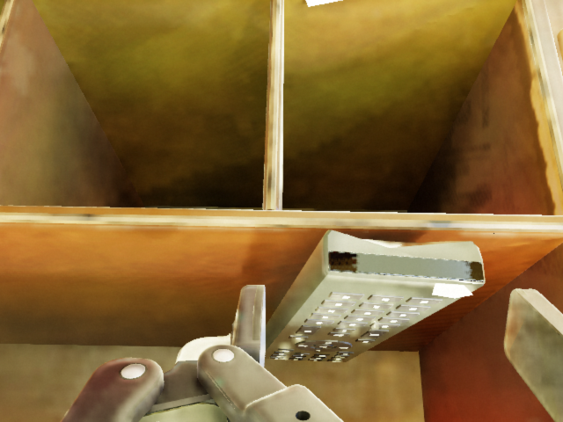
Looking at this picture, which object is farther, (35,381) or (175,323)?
(35,381)

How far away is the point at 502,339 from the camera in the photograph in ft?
0.846

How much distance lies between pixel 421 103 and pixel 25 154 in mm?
217

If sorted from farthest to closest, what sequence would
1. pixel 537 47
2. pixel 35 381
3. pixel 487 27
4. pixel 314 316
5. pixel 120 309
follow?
pixel 35 381 → pixel 120 309 → pixel 487 27 → pixel 537 47 → pixel 314 316

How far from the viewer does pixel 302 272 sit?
0.194 m

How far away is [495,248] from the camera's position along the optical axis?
0.682ft

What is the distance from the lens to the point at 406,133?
13.88 inches

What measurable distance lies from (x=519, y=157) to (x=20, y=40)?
228 mm

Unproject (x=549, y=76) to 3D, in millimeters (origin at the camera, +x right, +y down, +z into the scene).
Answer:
(109, -54, 220)

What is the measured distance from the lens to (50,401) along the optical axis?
15.81 inches

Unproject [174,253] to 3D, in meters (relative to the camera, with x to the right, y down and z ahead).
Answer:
(-0.043, 0.017, 0.220)

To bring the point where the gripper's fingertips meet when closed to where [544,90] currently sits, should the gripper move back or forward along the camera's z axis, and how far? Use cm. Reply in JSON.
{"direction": "forward", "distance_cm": 4.9}

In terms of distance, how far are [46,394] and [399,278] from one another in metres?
0.340

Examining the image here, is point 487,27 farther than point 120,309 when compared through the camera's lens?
No

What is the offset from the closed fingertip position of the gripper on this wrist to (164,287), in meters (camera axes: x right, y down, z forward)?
(-0.088, 0.008, 0.097)

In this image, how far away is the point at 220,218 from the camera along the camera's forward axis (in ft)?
0.630

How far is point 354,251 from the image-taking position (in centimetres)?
16.9

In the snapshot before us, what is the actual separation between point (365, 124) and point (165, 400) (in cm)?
26.5

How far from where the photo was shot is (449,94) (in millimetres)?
314

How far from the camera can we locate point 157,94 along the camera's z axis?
32.0 centimetres

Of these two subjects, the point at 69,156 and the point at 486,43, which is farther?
the point at 69,156

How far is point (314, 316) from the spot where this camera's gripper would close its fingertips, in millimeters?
42

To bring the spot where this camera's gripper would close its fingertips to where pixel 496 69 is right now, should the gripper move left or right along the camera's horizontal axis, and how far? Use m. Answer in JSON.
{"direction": "right", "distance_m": 0.076}

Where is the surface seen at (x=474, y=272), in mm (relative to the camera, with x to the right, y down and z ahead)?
(59, 19, 167)

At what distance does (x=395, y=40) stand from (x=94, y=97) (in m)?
0.176

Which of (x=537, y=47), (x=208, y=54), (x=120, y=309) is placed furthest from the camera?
(x=120, y=309)

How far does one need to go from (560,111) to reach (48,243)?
207 mm
